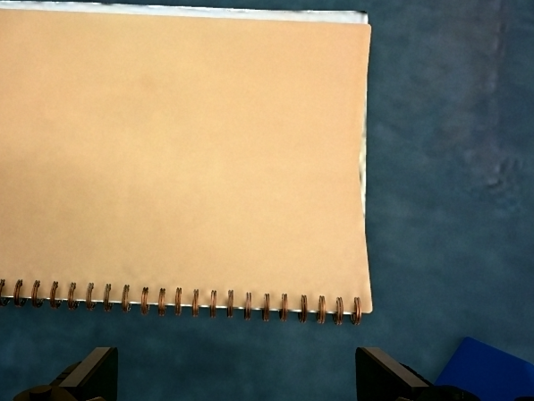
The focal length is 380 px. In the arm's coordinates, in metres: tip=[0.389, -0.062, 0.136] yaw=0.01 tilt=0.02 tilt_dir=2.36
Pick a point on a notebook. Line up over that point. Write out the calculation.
Notebook: pixel (75, 158)
Where the gripper would land: (232, 335)
Offset right in the picture ≈ -0.078 m
Offset up in the picture ≈ 0.087 m
Picture right, in the arm's axes = (cos(yaw), sin(yaw)) = (cos(0.01), sin(0.01)) = (1.000, 0.010)
Picture up, in the arm's axes = (-sin(yaw), cos(yaw)) = (-0.010, 1.000)
Move = offset right × picture right + offset up × picture up = -0.078 × (1.000, 0.010) + 0.087 × (-0.010, 1.000) = (-0.079, 0.086) m
Goal = tip + move = (0.389, -0.062) + (-0.079, 0.086) = (0.310, 0.024) m
Length of the move = √((-0.079)² + 0.086²) = 0.117 m
Lined up before the move (within 0.02 m)? 0.117 ≥ 0.02, so no
